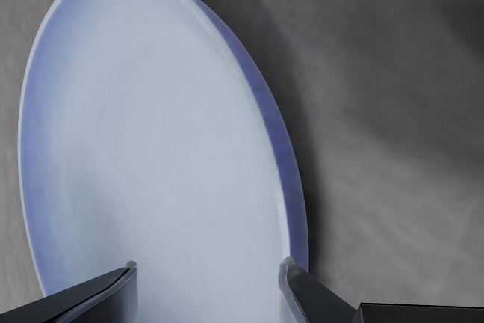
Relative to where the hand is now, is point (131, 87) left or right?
Hmm, left.
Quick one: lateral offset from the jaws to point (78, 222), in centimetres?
My estimate is 9.5 centimetres to the left.
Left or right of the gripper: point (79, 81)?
Left, as far as I can tell.
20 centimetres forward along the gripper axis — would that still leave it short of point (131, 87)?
no
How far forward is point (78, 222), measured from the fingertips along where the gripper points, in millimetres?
179 millimetres forward.
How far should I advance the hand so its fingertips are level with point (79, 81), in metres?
Point (79, 81) is 0.174 metres ahead.
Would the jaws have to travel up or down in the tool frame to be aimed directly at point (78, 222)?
Move the gripper down.
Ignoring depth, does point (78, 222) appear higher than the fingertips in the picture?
Yes.
